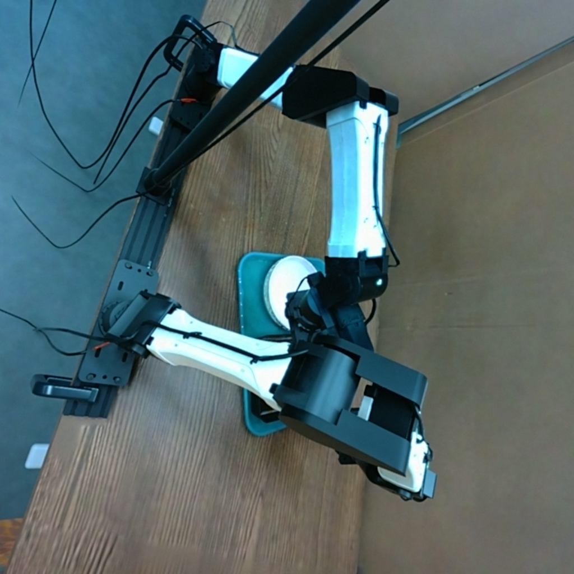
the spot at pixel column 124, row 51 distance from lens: 133 cm
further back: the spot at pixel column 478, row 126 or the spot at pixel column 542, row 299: The spot at pixel column 478, row 126
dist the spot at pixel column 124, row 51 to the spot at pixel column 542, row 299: 174 cm
